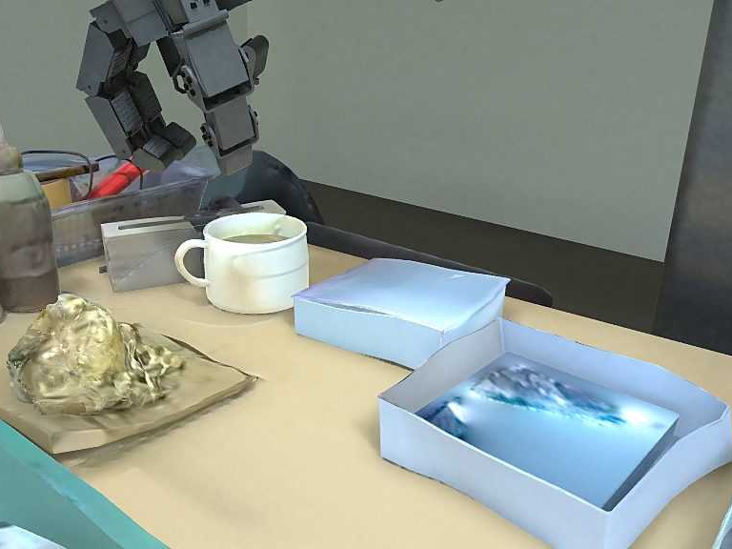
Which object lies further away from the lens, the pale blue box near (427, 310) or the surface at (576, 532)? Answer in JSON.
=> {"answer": "pale blue box near (427, 310)"}
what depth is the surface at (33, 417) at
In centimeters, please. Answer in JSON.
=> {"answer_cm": 37.8}
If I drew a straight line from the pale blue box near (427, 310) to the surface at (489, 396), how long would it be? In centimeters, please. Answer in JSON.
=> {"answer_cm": 9.7}
